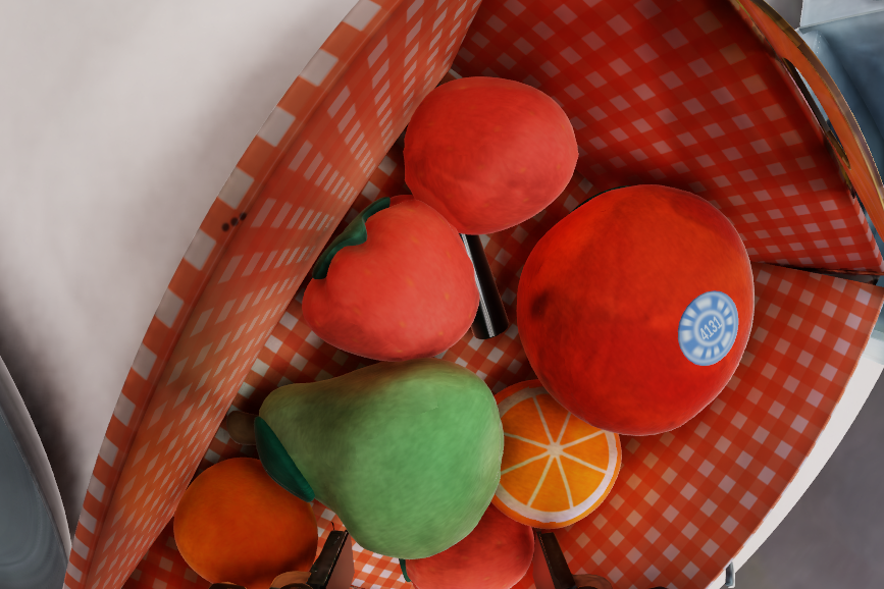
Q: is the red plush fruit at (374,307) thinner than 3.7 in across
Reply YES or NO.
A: YES
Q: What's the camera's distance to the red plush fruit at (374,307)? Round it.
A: 4 in
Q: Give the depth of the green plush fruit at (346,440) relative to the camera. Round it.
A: 4 in
